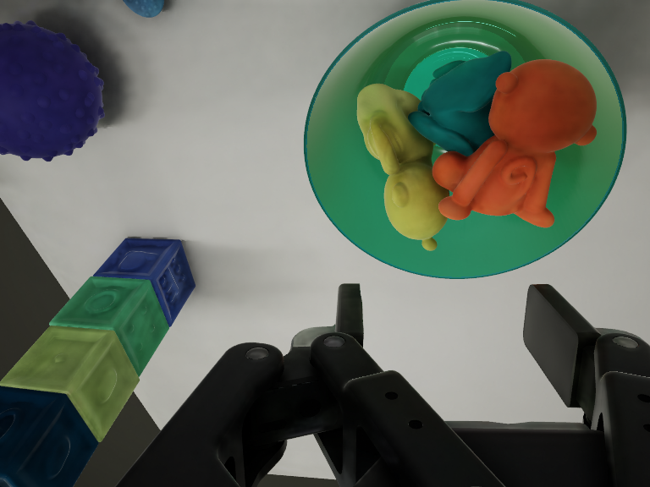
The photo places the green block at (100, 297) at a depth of 38.3 centimeters.
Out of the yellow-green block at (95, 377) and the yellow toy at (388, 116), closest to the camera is the yellow toy.
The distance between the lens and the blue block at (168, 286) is 41.6 centimeters.
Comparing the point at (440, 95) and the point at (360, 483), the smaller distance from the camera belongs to the point at (360, 483).
